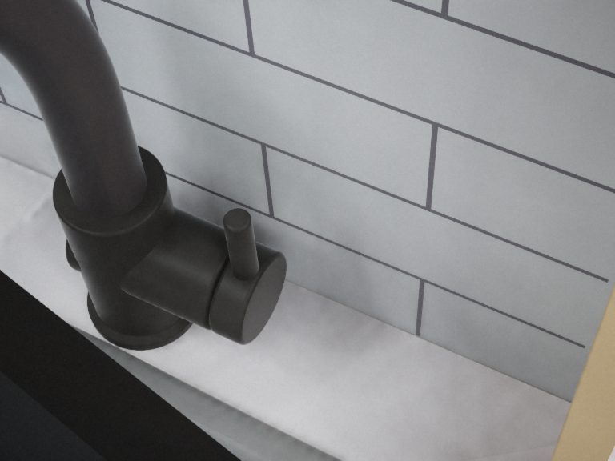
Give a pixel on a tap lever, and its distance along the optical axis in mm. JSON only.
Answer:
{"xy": [230, 309], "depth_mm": 331}

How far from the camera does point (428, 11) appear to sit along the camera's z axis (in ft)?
0.827

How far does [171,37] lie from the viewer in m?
0.307

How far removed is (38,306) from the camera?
0.667ft

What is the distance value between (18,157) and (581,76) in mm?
230

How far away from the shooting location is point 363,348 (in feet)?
1.231

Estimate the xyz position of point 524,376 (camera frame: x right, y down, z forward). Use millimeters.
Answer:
(66, 45, 364)

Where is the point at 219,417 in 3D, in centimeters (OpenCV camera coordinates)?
(-2.6, 5.6, 35.9)

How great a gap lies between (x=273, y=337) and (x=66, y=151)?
107 millimetres

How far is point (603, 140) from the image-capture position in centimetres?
25.9

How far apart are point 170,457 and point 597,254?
0.150 meters

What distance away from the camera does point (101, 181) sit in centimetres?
31.1

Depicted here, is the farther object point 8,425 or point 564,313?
point 564,313

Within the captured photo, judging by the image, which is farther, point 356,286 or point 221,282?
point 356,286

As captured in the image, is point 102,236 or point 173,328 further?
point 173,328

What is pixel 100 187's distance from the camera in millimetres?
314

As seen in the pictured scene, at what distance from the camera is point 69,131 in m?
0.293

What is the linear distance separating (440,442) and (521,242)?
0.266 feet
